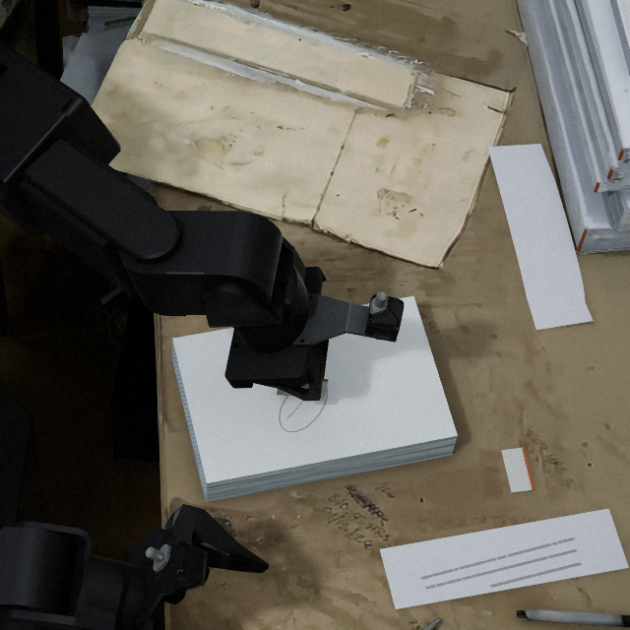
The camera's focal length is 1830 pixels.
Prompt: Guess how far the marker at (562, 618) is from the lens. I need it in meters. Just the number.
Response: 1.5

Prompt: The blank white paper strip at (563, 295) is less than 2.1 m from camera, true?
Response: yep

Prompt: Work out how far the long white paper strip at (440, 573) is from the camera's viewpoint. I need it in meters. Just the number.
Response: 1.5

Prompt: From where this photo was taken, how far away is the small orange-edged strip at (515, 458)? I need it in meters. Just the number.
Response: 1.6

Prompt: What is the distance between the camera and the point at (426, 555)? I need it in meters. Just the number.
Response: 1.5

